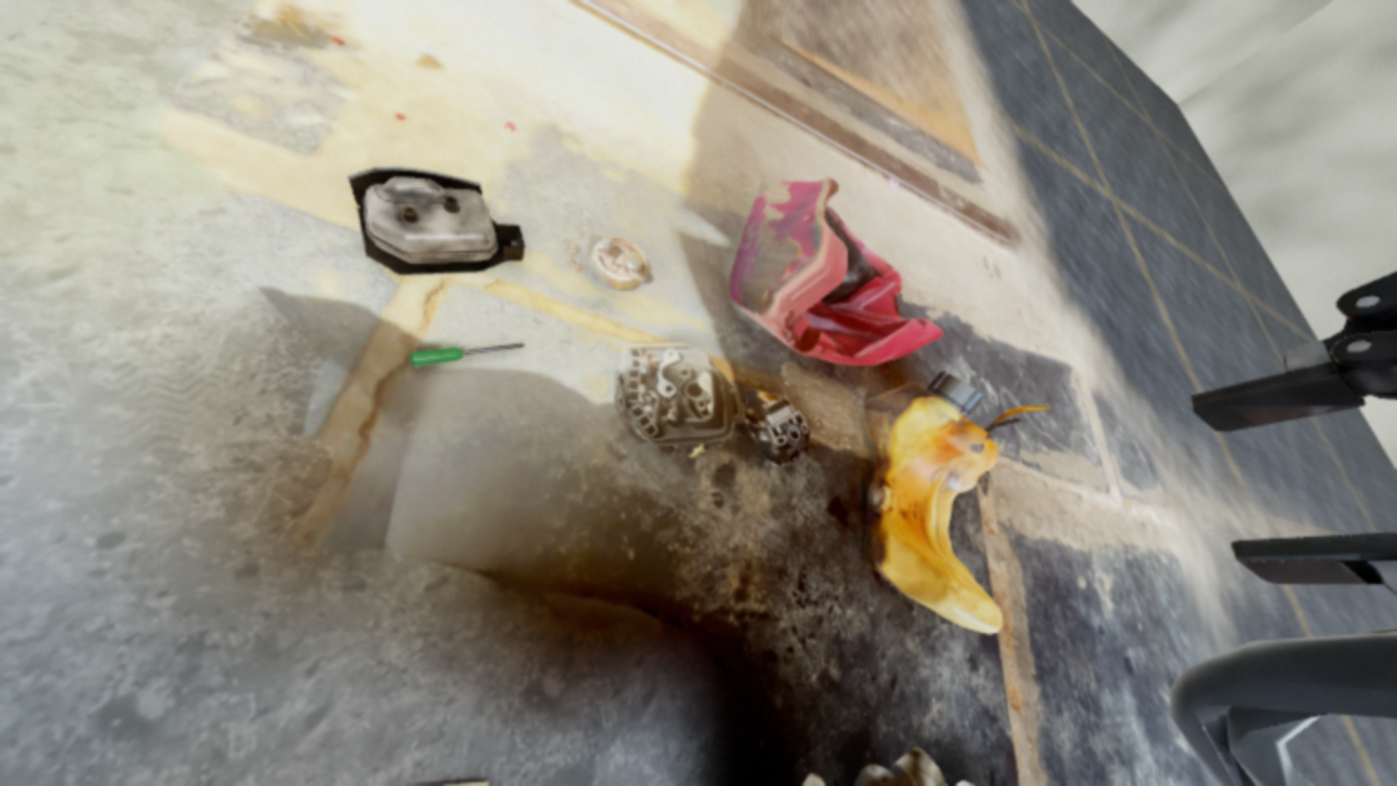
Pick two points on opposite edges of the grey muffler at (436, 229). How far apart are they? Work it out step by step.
Physical size ≈ 8.1 cm
Edges: (434, 171), (439, 274)
Size in pixels = sqrt((439 - 434)^2 + (274 - 171)^2) = 103 px
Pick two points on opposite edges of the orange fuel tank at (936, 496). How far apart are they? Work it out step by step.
Physical size ≈ 18.9 cm
Edges: (914, 600), (956, 409)
Size in pixels = sqrt((956 - 914)^2 + (600 - 409)^2) = 196 px
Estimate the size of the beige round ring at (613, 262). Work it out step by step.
Physical size ≈ 5.4 cm
Edges: (593, 252), (643, 278)
Size in pixels = sqrt((643 - 593)^2 + (278 - 252)^2) = 56 px
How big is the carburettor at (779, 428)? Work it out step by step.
Physical size ≈ 8.5 cm
Edges: (756, 389), (798, 461)
Size in pixels = sqrt((798 - 756)^2 + (461 - 389)^2) = 83 px
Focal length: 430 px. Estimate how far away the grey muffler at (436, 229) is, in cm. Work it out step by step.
Depth = focal length * physical size / size in pixels = 430 * 8.1 / 103 = 33.8 cm
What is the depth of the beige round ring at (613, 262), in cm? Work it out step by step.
Depth = focal length * physical size / size in pixels = 430 * 5.4 / 56 = 41.5 cm
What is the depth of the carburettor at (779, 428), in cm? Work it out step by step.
Depth = focal length * physical size / size in pixels = 430 * 8.5 / 83 = 44.0 cm
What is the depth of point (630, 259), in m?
0.444
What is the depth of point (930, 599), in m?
0.390
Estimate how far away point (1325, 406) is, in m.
0.161
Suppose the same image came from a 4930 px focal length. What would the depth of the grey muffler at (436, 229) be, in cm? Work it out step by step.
Depth = focal length * physical size / size in pixels = 4930 * 8.1 / 103 = 387.7 cm
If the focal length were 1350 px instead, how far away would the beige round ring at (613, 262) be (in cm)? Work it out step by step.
Depth = focal length * physical size / size in pixels = 1350 * 5.4 / 56 = 130.2 cm
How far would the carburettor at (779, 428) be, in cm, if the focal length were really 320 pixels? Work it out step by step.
Depth = focal length * physical size / size in pixels = 320 * 8.5 / 83 = 32.8 cm
